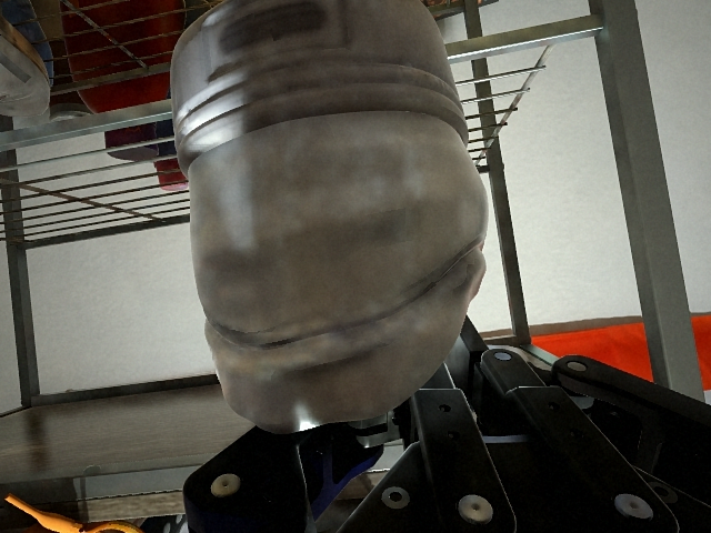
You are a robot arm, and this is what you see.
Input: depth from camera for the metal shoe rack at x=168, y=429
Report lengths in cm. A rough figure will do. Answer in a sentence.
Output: It's roughly 35 cm from the lens.
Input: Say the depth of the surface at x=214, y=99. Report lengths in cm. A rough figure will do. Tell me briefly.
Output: Looks like 9 cm.
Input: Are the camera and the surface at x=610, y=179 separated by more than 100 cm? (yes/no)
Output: no
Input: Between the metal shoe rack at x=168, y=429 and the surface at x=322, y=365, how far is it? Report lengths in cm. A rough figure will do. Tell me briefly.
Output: About 32 cm, straight-line.
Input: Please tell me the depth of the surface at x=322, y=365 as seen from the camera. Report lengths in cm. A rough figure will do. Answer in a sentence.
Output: That's 9 cm.
